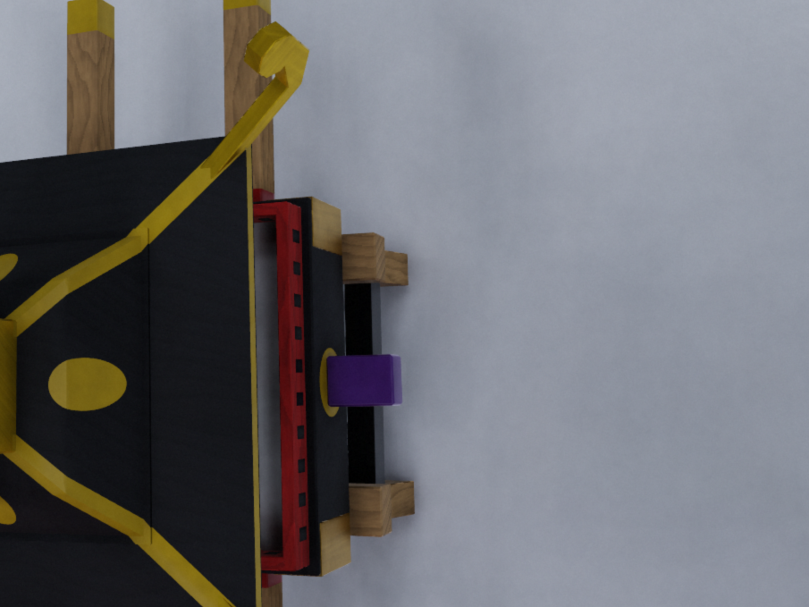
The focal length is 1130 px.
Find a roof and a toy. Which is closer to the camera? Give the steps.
Roof: at (81, 425), depth ≈ 27.6 cm
Toy: at (385, 379), depth ≈ 34.9 cm
Compare the depths: 27.6 < 34.9
Answer: roof
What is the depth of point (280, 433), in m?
0.349
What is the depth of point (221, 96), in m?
0.464
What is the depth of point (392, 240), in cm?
42.8
